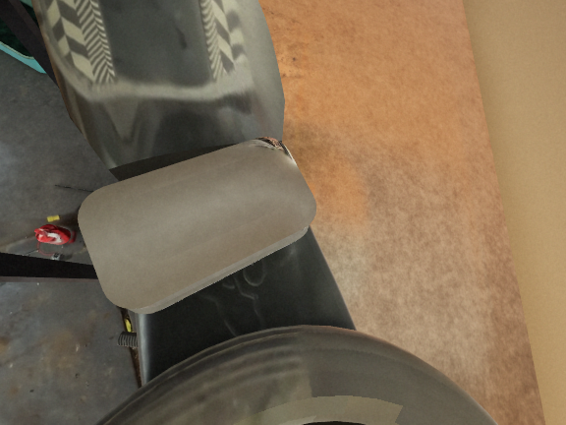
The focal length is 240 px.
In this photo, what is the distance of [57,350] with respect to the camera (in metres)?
0.90

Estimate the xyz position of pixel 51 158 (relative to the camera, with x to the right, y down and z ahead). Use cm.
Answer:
(-105.9, -24.6, 107.4)

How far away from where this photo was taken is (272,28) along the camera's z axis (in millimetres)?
1639

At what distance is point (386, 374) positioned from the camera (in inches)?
8.72

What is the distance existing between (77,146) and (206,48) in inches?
48.76

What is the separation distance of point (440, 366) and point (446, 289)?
404 millimetres

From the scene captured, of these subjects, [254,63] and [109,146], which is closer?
[109,146]

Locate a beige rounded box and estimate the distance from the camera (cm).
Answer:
[171, 236], 17.8 cm

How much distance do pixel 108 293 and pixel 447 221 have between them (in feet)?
5.93

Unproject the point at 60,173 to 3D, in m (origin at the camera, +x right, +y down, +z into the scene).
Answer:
(-1.010, -0.177, 1.066)

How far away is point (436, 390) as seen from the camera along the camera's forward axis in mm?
232

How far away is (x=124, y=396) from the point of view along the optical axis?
907 mm

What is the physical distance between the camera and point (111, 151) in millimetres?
246

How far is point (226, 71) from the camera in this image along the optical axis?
274mm

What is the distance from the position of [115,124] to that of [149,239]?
14.8cm

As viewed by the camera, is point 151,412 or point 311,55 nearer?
point 151,412

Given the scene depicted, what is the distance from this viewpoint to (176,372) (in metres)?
0.20

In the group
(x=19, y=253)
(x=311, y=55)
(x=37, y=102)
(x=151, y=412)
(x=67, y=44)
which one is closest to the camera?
(x=151, y=412)
